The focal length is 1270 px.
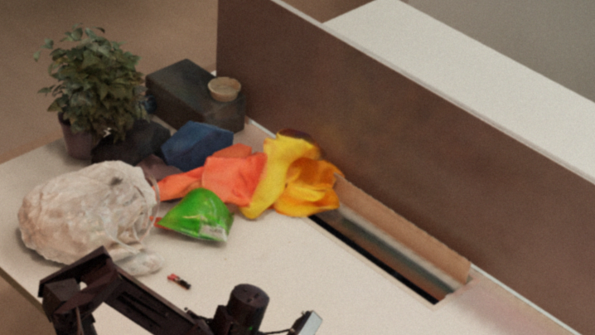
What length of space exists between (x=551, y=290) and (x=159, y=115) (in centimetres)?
98.2

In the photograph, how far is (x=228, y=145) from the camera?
272.0 cm

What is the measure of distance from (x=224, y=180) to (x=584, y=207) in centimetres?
73.7

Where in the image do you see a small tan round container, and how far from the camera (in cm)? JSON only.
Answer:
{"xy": [230, 91], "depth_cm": 278.0}

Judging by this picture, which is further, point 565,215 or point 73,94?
point 73,94

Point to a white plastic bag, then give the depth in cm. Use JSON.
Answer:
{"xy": [113, 190], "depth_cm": 242.3}

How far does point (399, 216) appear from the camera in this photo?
8.324 ft

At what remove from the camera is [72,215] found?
2.371 meters

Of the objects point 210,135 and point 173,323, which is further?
point 210,135

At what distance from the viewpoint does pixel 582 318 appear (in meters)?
2.321

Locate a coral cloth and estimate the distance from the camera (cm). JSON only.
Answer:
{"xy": [226, 172], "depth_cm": 255.5}

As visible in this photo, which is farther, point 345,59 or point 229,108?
point 229,108

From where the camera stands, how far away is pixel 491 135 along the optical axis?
2310 millimetres

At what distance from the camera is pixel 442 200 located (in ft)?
8.122

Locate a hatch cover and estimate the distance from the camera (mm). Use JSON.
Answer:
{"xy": [361, 207], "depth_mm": 2611}

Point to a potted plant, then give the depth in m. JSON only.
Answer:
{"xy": [89, 91], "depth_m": 2.520}

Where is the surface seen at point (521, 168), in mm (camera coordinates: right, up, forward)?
(404, -2, 2287)

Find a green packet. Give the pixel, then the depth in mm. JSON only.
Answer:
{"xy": [215, 216], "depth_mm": 2492}

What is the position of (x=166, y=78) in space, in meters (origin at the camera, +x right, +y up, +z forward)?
(-0.291, 0.198, 2.815)

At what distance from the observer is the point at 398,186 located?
8.384 feet

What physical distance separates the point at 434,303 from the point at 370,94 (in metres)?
0.429

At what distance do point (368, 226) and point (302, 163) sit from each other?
0.623 ft

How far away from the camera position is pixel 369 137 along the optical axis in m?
2.563
